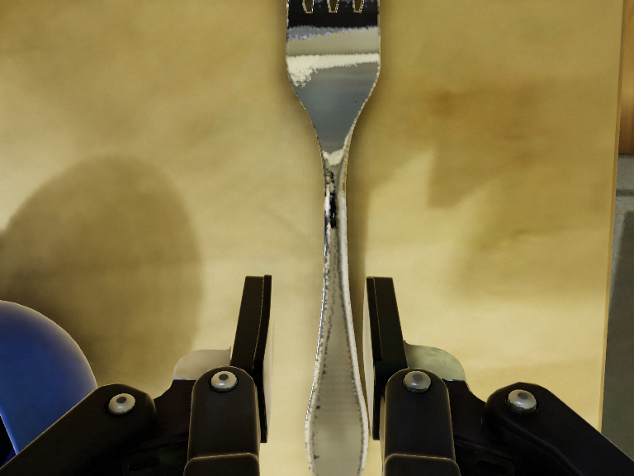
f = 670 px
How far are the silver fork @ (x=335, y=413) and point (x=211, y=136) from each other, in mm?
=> 101
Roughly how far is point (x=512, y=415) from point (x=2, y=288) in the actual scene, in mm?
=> 169
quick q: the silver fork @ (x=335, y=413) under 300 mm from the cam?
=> Yes.
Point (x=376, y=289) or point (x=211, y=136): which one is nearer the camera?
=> point (x=376, y=289)
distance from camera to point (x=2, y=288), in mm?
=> 218
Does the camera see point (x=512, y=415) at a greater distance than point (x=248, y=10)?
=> No.
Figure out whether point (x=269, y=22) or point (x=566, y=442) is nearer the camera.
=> point (x=566, y=442)
